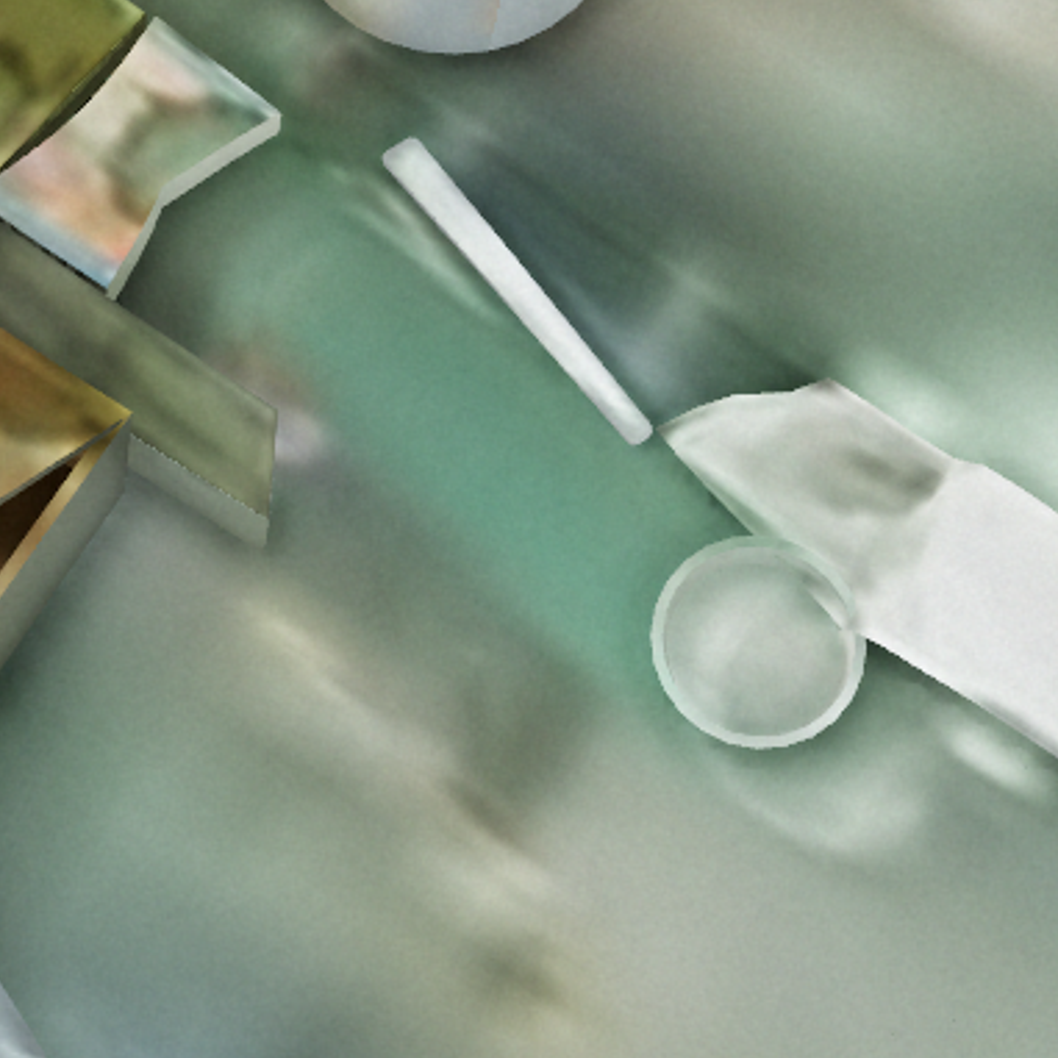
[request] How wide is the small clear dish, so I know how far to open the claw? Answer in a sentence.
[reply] For the small clear dish, the width is 4.7 cm.
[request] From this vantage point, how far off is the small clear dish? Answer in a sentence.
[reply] The distance from the camera to the small clear dish is 88.0 cm.
